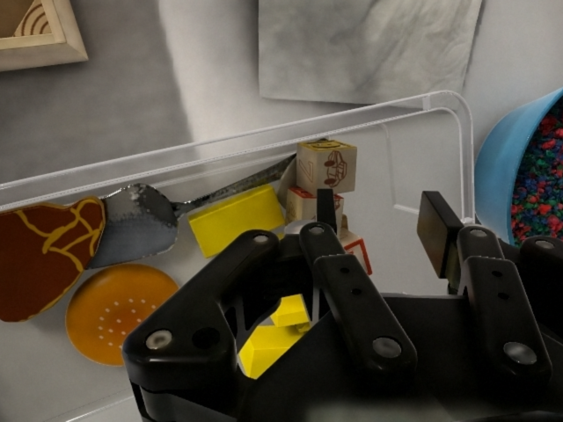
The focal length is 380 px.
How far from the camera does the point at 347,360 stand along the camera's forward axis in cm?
7.9

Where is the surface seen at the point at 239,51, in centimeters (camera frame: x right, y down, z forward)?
(-2.7, -10.3, 24.3)

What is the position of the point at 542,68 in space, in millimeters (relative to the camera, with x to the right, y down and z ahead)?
(235, -128, 326)

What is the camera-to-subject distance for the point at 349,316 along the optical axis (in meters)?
0.081

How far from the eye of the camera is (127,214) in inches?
9.28

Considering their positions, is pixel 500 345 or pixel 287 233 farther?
pixel 287 233

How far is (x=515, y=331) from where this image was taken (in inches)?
2.97

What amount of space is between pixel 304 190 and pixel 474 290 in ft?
0.591

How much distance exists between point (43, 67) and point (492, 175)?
1.021 ft

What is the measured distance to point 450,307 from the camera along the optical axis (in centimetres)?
9.3

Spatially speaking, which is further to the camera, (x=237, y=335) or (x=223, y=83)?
(x=223, y=83)

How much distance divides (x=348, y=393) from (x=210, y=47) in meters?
0.222

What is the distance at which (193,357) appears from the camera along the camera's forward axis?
0.078m

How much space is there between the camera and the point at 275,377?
7.6cm

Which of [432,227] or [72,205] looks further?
[72,205]

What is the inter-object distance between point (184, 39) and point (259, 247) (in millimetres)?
171

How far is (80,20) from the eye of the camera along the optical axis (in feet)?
0.699
